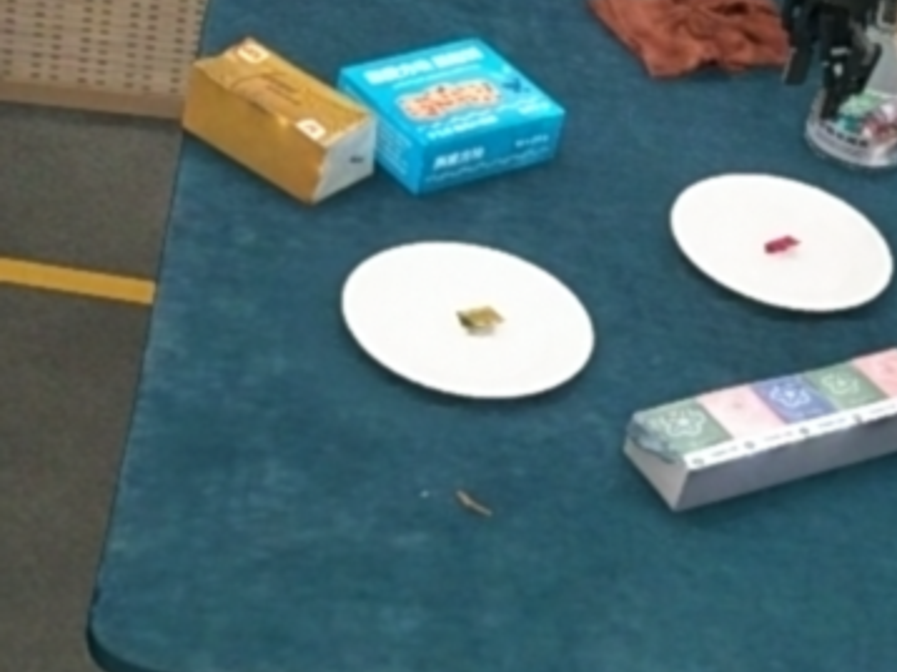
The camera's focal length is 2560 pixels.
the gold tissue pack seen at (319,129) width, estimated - 0.10 m
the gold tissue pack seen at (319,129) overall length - 0.18 m
